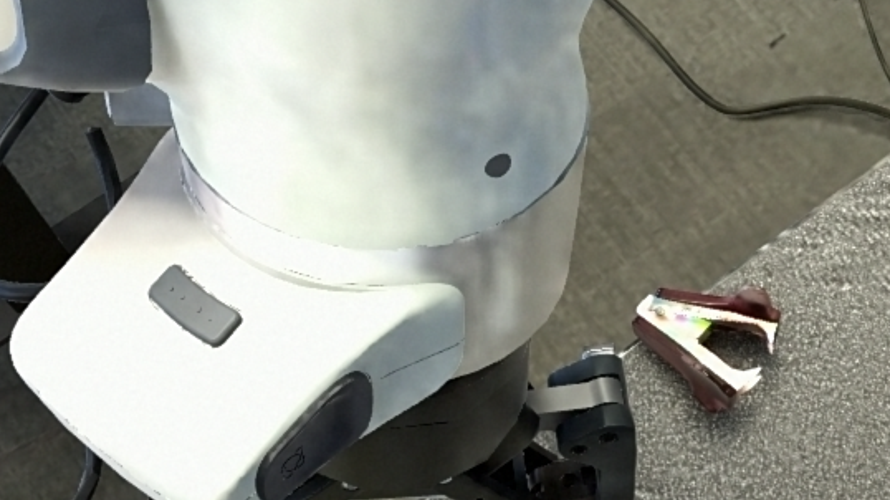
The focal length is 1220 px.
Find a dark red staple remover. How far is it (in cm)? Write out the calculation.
Position in the image: (750, 308)
Edges: (674, 367), (759, 286)
Span in the image = sqrt((759 - 674)^2 + (367 - 286)^2) = 117 px
Actual span ≈ 4.9 cm
Distance from the camera = focal length * actual span / span in the image = 1220 * 4.9 / 117 = 51.1 cm
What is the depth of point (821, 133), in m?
1.534
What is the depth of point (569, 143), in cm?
24.8
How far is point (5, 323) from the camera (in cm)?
131.4
